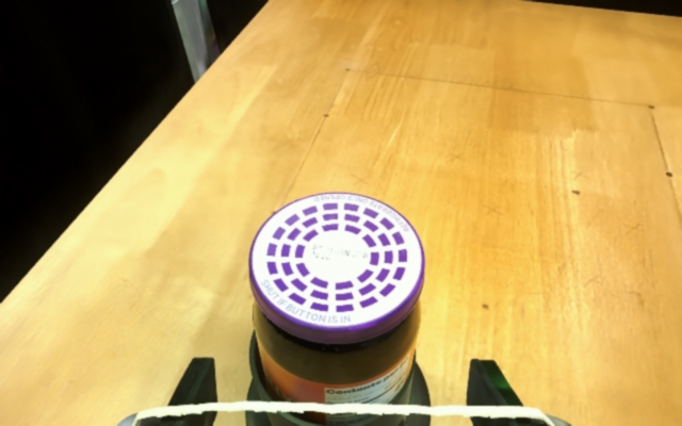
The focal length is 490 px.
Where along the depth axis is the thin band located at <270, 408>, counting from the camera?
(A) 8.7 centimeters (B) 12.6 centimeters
(B)
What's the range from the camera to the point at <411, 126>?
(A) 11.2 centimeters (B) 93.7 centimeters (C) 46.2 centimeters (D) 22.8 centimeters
(C)
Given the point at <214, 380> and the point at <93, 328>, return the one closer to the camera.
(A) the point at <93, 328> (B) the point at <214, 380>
(B)
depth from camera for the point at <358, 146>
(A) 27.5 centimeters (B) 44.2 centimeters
(B)
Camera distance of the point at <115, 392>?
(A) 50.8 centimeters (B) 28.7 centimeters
(B)
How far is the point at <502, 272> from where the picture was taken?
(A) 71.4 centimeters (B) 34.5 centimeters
(B)
